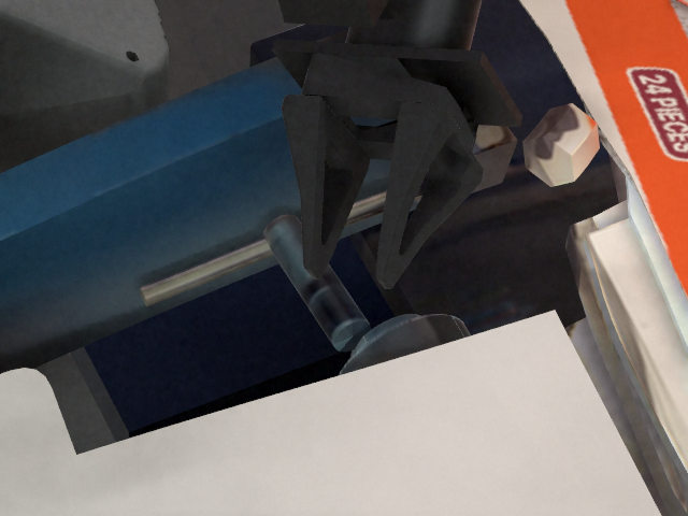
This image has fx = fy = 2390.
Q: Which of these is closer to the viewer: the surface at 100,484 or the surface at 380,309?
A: The surface at 100,484
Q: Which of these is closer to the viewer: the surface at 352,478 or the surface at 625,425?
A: The surface at 352,478
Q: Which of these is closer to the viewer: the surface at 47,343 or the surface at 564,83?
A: The surface at 47,343
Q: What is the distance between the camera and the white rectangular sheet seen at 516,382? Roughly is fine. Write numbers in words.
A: Four feet
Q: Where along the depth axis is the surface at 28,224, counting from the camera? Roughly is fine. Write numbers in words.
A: Four feet
